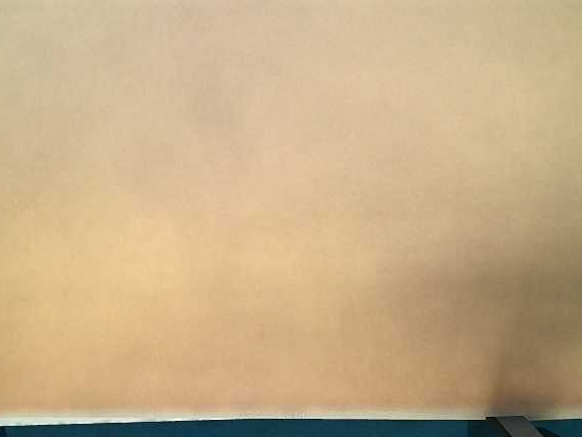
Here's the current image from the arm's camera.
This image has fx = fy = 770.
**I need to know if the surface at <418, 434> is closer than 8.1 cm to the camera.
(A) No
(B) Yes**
(A) No

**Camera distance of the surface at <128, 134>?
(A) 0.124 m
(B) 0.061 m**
(A) 0.124 m

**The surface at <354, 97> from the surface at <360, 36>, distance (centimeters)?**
1.0 cm

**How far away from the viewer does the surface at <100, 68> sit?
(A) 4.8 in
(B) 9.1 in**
(A) 4.8 in

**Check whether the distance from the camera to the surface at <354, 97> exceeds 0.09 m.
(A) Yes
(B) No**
(A) Yes

